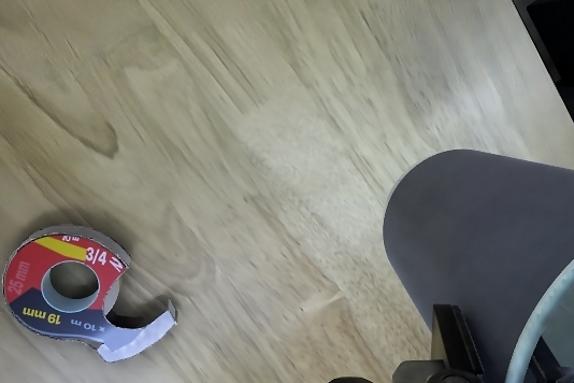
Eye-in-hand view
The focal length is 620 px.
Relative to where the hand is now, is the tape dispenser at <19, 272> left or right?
left
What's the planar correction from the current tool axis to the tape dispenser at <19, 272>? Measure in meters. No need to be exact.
left 0.21, down 0.04
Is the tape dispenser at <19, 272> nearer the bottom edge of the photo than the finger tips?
no
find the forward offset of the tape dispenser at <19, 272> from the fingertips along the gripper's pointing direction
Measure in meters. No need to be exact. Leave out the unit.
0.15
